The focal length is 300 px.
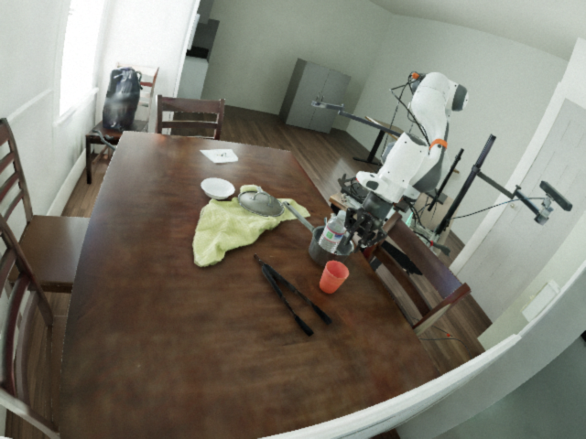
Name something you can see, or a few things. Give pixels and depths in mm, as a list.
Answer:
- orange cup (326, 285): 877 mm
- green towel (226, 232): 953 mm
- clear water bottle (330, 243): 950 mm
- steel pot lid (246, 198): 1158 mm
- chair (48, 428): 447 mm

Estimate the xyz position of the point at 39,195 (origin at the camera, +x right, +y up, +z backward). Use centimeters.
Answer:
(-151.0, 14.5, -130.3)

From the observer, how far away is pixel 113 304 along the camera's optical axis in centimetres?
61.3

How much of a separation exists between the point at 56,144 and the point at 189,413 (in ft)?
6.223

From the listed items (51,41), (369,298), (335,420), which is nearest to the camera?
(335,420)

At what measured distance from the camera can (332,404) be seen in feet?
1.942

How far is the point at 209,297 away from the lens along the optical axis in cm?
74.3

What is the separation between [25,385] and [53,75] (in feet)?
5.341

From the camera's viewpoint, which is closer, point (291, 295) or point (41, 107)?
point (291, 295)

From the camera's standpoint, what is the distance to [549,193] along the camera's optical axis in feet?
2.607

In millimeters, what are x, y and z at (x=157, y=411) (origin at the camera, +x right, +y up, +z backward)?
(-270, -381, -457)

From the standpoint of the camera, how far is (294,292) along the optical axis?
852 mm

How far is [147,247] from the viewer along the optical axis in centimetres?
80.5

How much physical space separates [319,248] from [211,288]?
14.81 inches

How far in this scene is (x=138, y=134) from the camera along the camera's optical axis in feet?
4.504

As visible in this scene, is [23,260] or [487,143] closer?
[23,260]

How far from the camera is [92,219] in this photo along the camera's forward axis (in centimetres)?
80.0

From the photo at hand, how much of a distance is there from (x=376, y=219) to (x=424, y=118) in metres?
0.365
